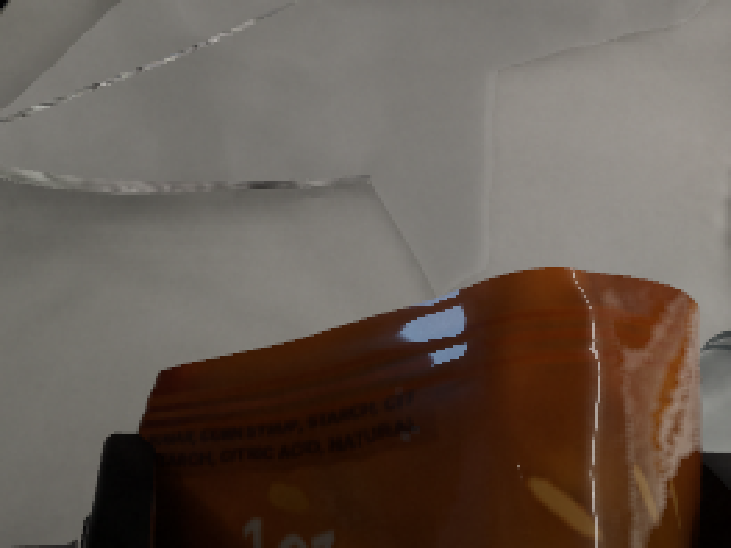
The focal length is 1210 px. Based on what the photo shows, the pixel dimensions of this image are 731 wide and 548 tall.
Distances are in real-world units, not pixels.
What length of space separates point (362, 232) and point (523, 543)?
0.226 m

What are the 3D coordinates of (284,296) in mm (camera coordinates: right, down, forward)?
(-22, 6, 317)

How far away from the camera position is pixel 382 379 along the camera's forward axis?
0.125 m

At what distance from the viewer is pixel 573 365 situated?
117 millimetres

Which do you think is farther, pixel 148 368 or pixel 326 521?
pixel 148 368

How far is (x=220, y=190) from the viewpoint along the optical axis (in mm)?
317

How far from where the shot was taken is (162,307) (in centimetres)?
30.6

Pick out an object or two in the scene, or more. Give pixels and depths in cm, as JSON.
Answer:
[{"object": "clear plastic packaging", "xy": [346, 79], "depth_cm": 35.5}]

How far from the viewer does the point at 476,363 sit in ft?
0.388

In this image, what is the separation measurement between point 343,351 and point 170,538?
35 mm

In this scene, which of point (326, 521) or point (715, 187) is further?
point (715, 187)

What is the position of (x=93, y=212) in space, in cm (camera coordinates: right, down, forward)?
(-7.3, -1.6, 31.8)

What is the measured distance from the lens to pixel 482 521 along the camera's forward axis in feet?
0.376

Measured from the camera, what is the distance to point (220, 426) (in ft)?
0.462

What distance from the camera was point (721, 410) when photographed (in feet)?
0.900

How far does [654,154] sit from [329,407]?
0.269 metres

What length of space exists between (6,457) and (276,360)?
0.517ft
